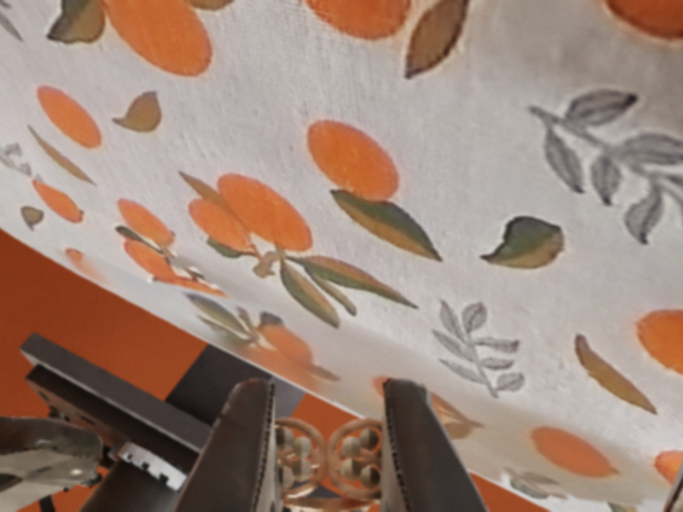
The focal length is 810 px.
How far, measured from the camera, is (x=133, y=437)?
394mm

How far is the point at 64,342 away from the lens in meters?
0.822

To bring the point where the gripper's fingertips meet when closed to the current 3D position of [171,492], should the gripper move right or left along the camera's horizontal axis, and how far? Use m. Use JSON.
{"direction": "left", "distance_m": 0.079}

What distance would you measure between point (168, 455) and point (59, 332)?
494mm

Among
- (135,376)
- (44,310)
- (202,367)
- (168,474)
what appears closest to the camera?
(168,474)

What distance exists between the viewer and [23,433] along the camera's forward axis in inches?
4.80

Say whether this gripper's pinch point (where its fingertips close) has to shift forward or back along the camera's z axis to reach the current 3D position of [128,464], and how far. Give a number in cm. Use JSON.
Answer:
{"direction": "forward", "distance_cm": 28.8}

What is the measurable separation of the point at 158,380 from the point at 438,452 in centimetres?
71.9

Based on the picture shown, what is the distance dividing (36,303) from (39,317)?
0.021 meters

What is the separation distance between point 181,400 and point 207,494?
351 millimetres

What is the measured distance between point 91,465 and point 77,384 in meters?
0.306

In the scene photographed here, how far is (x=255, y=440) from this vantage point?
87 mm

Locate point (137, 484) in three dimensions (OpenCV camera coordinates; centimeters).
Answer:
(-9.7, 10.9, 38.2)

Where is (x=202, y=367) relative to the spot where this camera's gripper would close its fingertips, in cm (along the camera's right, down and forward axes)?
(-7.3, 4.0, 32.5)

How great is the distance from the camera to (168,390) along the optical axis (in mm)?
763

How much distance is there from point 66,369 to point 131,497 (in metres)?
0.081

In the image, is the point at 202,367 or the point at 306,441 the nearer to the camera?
the point at 306,441

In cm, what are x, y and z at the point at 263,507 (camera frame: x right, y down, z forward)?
(-0.8, 2.6, 8.3)

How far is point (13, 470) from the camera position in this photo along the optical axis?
12.8 cm

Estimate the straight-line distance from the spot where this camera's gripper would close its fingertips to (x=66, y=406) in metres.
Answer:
0.357

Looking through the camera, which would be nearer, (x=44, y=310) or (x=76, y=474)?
(x=76, y=474)

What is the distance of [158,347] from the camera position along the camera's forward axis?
0.797 metres

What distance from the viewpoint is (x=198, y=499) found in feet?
0.253

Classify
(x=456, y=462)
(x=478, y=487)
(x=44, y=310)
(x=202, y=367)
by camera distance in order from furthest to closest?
(x=44, y=310) > (x=478, y=487) > (x=202, y=367) > (x=456, y=462)

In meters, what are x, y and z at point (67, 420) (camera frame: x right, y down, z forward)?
(-0.154, 0.092, 0.449)

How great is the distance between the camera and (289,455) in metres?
0.102
